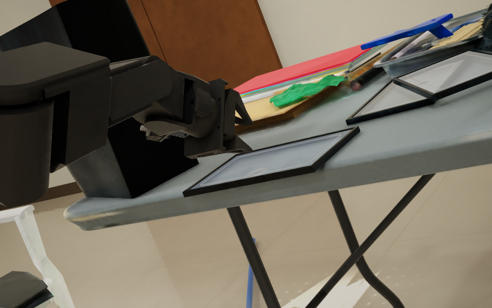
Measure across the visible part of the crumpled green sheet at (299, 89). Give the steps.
True size: about 15.6 cm
Endpoints: (269, 100), (343, 76)
Apparent size = sqrt((343 - 269)^2 + (100 - 76)^2) = 78 px
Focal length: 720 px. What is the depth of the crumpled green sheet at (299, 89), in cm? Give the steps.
Depth = focal length * true size / apparent size = 720 * 15.6 / 78 = 144.0 cm
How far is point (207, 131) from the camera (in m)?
0.958
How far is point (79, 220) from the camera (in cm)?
130.0
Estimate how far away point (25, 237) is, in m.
2.140
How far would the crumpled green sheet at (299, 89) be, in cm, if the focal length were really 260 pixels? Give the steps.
Depth = focal length * true size / apparent size = 260 * 15.6 / 78 = 52.0 cm
